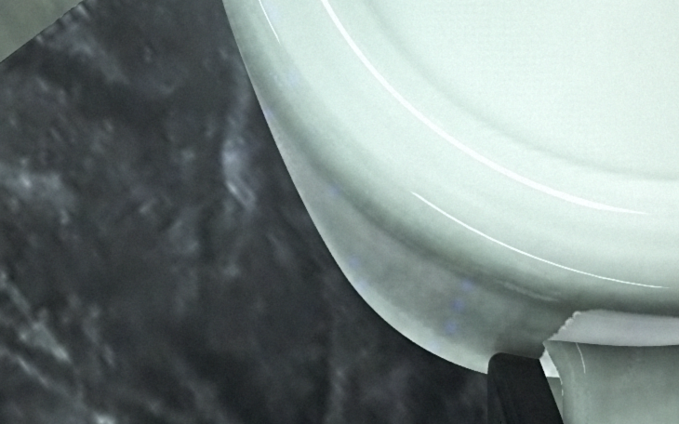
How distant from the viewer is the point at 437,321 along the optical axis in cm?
15.9

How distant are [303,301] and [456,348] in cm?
6.8

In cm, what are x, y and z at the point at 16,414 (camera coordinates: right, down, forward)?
(-6.7, 4.2, 24.2)

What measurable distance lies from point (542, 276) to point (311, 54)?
0.032 metres

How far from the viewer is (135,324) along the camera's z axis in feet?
0.800

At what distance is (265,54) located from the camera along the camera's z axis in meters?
0.122

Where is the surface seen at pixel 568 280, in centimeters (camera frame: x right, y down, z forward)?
(2.3, 0.7, 11.4)

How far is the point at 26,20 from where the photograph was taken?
1.296 m

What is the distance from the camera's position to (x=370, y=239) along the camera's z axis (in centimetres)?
13.4

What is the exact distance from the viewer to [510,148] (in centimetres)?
11.5

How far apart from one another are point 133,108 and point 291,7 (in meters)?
0.138

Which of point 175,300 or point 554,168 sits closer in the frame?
point 554,168

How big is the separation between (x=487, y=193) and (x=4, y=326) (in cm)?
15.8

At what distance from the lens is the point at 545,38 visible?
12.0cm

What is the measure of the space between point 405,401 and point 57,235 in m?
0.081

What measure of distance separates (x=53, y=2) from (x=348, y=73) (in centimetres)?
124.0

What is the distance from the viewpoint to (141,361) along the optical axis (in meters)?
0.242

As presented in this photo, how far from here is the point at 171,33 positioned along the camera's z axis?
0.256 m

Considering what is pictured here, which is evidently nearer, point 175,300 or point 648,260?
point 648,260

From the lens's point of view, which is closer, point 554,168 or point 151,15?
point 554,168

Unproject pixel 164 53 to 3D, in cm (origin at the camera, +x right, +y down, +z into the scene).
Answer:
(-3.8, -3.4, 25.5)
